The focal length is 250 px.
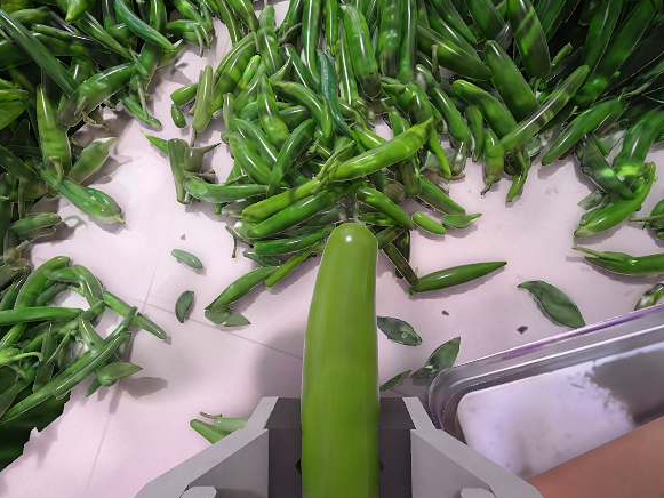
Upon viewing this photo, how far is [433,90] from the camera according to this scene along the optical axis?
317 millimetres

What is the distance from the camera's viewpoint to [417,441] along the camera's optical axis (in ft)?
0.188

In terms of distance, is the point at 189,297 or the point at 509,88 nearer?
the point at 509,88

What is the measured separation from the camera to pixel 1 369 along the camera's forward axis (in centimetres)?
32.2

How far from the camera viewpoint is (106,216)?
367 mm

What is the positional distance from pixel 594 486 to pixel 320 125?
428 mm

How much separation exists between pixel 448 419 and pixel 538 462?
0.082m

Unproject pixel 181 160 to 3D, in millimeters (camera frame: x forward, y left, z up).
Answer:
(350, 209, 124)

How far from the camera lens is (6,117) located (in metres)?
0.346

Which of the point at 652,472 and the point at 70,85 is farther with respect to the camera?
the point at 70,85

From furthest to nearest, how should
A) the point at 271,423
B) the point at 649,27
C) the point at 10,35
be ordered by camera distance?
the point at 10,35
the point at 649,27
the point at 271,423

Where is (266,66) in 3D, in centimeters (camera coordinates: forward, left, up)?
(35.0, 9.1, 25.9)

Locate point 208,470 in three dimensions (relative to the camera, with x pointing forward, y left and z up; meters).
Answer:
(0.049, 0.024, -0.043)

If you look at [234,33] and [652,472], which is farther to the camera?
[234,33]

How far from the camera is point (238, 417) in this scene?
34.0 centimetres

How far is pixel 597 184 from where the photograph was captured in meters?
0.292

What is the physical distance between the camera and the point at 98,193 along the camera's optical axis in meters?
0.377

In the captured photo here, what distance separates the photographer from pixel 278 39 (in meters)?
0.355

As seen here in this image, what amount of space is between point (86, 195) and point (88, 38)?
0.225 metres

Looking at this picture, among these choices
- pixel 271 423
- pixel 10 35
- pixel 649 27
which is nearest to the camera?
pixel 271 423

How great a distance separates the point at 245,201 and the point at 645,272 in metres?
0.495

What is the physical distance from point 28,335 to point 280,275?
1.283 ft

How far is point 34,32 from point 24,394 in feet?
1.637
